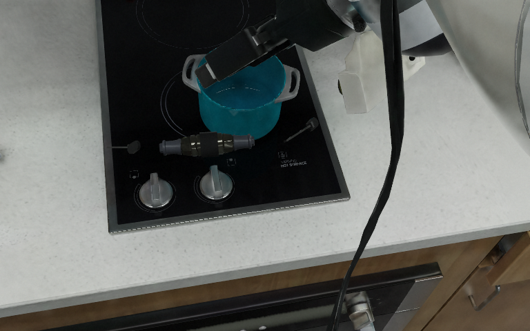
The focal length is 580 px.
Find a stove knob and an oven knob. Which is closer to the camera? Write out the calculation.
Stove knob: at (217, 184), depth ≈ 71.7 cm
Oven knob: at (354, 312), depth ≈ 86.1 cm
Depths: 71.7 < 86.1
Answer: stove knob
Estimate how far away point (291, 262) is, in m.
0.698
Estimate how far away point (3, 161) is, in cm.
74.6
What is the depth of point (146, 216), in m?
0.709
